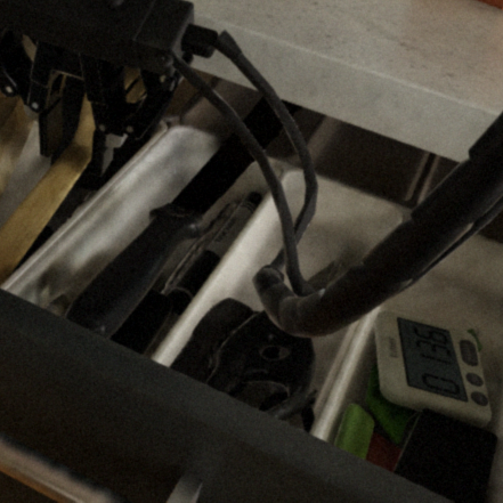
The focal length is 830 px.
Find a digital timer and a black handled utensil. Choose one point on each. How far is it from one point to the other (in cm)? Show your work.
Digital timer: pixel (443, 373), depth ≈ 49.8 cm
Black handled utensil: pixel (170, 229), depth ≈ 50.5 cm
Gap across the image ≈ 18.5 cm
Depth gap = 50.5 - 49.8 = 0.7 cm
Straight-line distance = √(gap across the image² + depth gap²) = √(18.5² + 0.7²) = 18.5 cm
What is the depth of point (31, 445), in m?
0.40
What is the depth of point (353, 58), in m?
0.51
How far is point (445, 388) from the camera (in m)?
0.49
